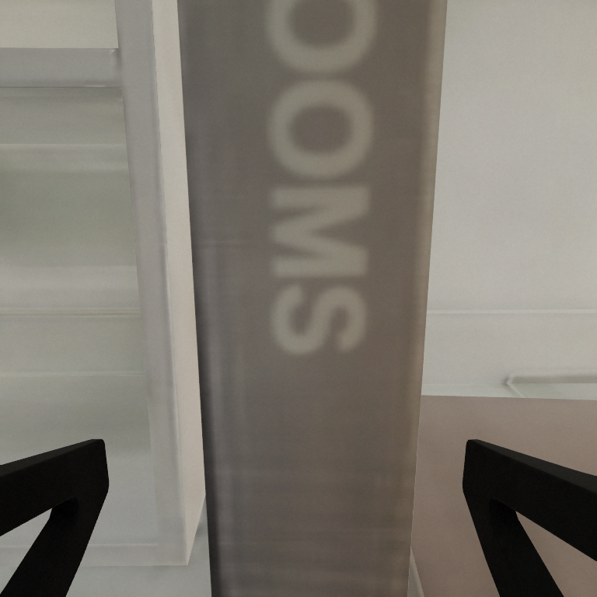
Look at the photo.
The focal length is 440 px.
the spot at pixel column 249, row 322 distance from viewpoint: 75 mm
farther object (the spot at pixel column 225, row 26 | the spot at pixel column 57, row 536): The spot at pixel column 57, row 536
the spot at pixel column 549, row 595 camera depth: 82 mm
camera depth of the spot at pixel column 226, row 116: 67 mm
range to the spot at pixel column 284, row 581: 87 mm
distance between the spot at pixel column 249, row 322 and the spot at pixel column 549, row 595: 76 mm
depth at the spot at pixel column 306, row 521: 84 mm
